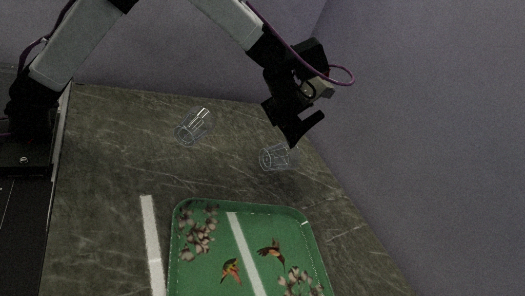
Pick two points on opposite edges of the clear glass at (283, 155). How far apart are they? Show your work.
Physical size ≈ 11.5 cm
Edges: (258, 158), (300, 154)
Size in the image = √((300 − 258)² + (158 − 154)²) = 42 px
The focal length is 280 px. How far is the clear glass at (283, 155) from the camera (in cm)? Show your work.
Distance from the camera = focal length × physical size ÷ size in the image = 280 × 11.5 ÷ 42 = 76.7 cm
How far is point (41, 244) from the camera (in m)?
0.443
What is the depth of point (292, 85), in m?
0.582
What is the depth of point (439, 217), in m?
0.603
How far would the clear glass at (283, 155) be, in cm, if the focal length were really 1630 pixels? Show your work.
Distance from the camera = focal length × physical size ÷ size in the image = 1630 × 11.5 ÷ 42 = 446.3 cm
